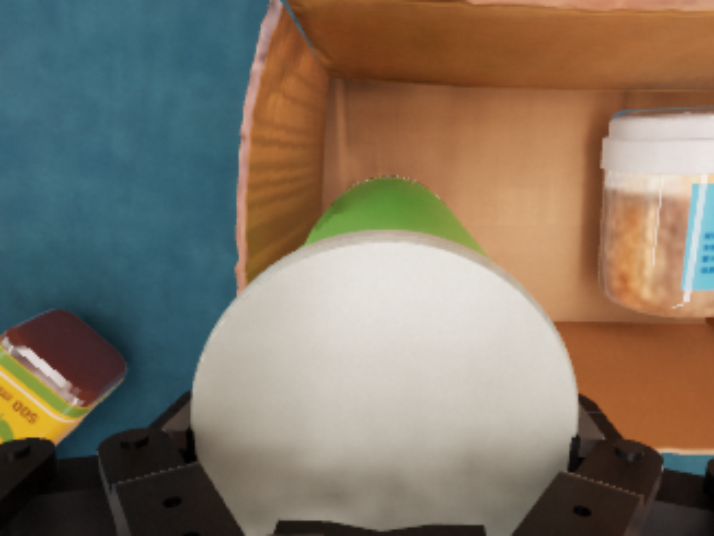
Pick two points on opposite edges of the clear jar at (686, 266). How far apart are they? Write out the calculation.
Real span ~ 6.3 cm
Opposite edges: (686, 175), (686, 317)
Apparent span = 317 - 175 = 142 px
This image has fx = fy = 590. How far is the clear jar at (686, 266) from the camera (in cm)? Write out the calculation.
Depth = focal length * real span / apparent span = 590 * 6.3 / 142 = 26.2 cm
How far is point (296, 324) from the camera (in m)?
0.108
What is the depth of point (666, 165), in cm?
24.7
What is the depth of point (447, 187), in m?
0.318
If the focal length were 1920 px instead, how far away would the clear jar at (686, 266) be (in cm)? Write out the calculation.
Depth = focal length * real span / apparent span = 1920 * 6.3 / 142 = 85.2 cm
